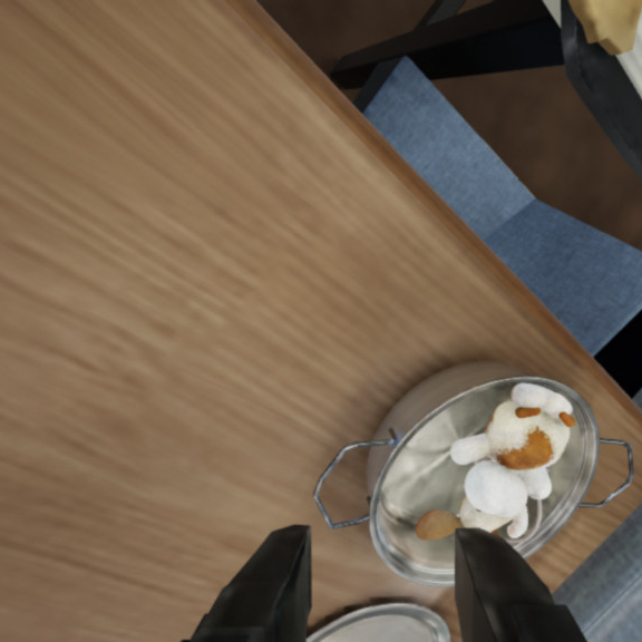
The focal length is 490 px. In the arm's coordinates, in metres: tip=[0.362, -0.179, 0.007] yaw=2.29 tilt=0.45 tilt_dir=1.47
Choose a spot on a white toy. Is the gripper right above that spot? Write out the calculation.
White toy: at (537, 443)
Going straight down, the gripper lands at: (331, 428)
Error right in the picture ≈ 0.077 m
Error up in the picture ≈ -0.005 m
Picture right, in the arm's axes = (cos(yaw), sin(yaw)) = (cos(2.29), sin(2.29)) = (-0.659, 0.752)
Picture up, in the arm's axes = (-sin(yaw), cos(yaw)) = (-0.752, -0.659)
Move = error right * picture right + error up * picture up = 0.077 * (-0.659, 0.752) + (-0.005) * (-0.752, -0.659) = (-0.047, 0.061) m
Goal = tip + move = (0.362, -0.179) + (-0.047, 0.061) = (0.315, -0.118) m
Length of the move = sqrt((-0.047)^2 + 0.061^2) = 0.077 m
Lined up (within 0.02 m)? 0.077 >= 0.02, so no
